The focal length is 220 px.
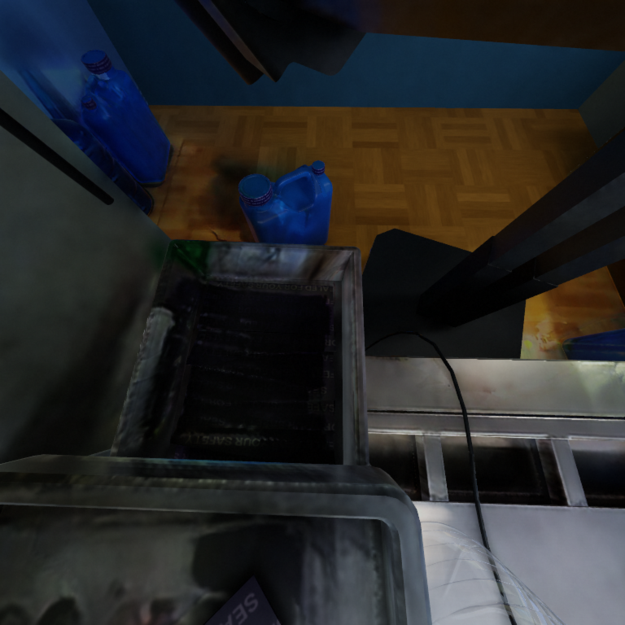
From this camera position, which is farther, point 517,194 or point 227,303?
point 517,194

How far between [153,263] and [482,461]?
481 mm

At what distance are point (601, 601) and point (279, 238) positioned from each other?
1.038 meters

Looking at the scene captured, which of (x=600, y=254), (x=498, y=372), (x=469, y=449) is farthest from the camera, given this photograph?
(x=600, y=254)

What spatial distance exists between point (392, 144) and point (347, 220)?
0.677 metres

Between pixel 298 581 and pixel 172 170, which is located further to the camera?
pixel 172 170

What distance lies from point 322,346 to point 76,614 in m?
0.138

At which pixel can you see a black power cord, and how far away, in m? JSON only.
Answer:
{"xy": [474, 481], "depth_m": 0.266}

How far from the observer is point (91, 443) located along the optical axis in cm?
13.0

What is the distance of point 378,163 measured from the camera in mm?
1363

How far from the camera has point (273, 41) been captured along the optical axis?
0.201 ft

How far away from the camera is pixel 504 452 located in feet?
1.074

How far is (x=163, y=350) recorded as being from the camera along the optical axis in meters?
0.128

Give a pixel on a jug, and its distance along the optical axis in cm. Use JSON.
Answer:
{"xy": [302, 211], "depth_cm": 85.6}

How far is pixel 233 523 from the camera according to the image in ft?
0.262

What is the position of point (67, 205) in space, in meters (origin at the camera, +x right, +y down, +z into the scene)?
(-0.123, -0.054, 0.110)

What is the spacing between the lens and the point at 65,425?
11.6 cm

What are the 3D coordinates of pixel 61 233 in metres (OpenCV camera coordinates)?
(-0.124, -0.039, 0.108)

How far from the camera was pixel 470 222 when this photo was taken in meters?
1.222
